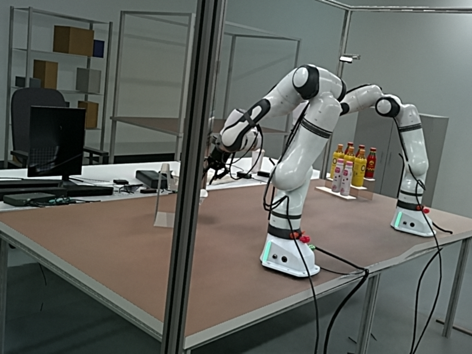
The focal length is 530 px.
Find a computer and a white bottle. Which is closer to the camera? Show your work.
Computer: at (76, 190), depth ≈ 255.0 cm
White bottle: at (345, 182), depth ≈ 323.9 cm
Compare the depths: 255.0 < 323.9
Answer: computer
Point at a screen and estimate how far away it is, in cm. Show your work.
Location: (65, 129)
Opposite edges: (28, 145), (83, 148)
Apparent span = sqrt((83 - 28)^2 + (148 - 145)^2) = 55 px
Actual span ≈ 27.5 cm
Distance = focal length * actual span / apparent span = 530 * 27.5 / 55 = 265.0 cm
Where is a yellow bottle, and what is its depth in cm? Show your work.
Location: (360, 163)
Opposite edges: (355, 186), (362, 153)
Apparent span = sqrt((362 - 355)^2 + (186 - 153)^2) = 34 px
Actual span ≈ 20.8 cm
Distance = focal length * actual span / apparent span = 530 * 20.8 / 34 = 324.2 cm
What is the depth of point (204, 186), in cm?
297.3
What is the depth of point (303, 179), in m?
1.843
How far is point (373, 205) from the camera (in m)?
3.197
